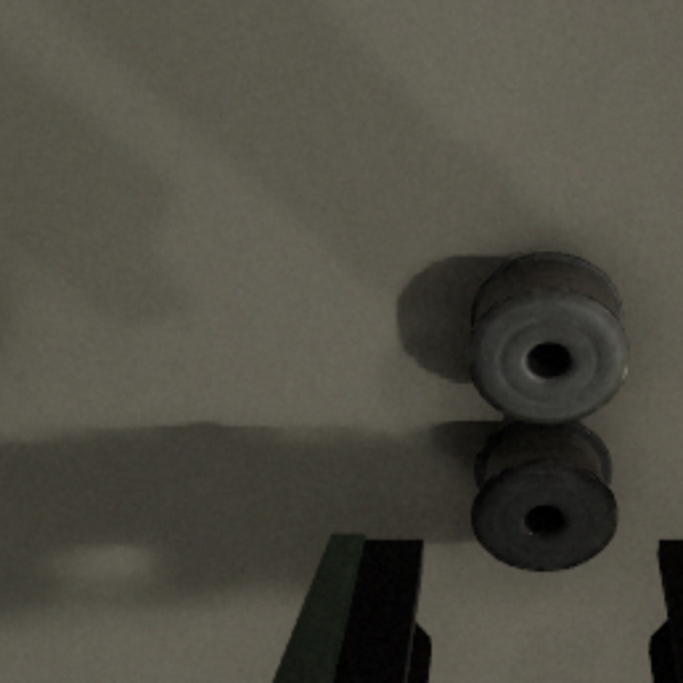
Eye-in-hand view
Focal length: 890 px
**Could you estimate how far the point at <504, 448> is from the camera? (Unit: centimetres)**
The depth is 13.7 cm.

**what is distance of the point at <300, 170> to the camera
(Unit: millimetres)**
Looks like 122 mm.

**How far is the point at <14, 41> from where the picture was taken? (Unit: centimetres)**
The camera is 11.9 cm from the point at <14, 41>.

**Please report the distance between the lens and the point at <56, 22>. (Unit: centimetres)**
That's 11.7 cm.

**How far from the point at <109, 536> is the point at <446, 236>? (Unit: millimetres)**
Somewhere around 82 mm.

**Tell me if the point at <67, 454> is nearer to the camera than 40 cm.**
Yes

